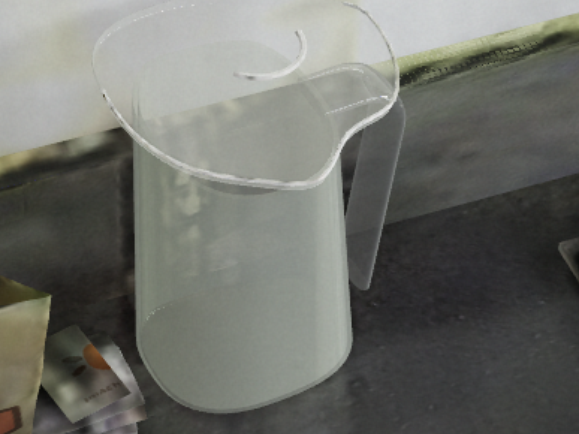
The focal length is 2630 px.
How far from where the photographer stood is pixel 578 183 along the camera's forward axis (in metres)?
1.39

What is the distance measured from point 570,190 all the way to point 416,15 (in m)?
0.15

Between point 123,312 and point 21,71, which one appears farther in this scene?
point 123,312

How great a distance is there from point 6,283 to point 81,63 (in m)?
0.32

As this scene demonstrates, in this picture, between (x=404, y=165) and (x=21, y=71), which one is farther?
(x=404, y=165)

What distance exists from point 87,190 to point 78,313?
83 mm

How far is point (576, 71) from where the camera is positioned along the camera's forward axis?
1.34 metres

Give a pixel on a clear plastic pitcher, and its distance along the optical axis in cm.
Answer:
[241,319], 120.5 cm

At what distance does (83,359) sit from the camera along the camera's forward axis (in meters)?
1.24

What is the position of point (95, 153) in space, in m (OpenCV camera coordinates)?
(-0.093, -0.030, 1.252)

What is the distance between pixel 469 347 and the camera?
131.0cm

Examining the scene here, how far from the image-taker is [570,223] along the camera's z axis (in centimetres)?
137.1

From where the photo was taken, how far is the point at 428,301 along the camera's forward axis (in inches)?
52.35

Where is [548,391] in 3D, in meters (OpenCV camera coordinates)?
(0.127, 0.086, 1.293)

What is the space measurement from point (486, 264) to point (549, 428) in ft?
0.36

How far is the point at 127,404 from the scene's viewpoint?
48.69 inches

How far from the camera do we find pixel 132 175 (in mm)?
1262

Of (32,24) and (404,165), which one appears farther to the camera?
(404,165)

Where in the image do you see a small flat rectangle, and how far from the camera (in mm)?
(68, 383), 1234 mm
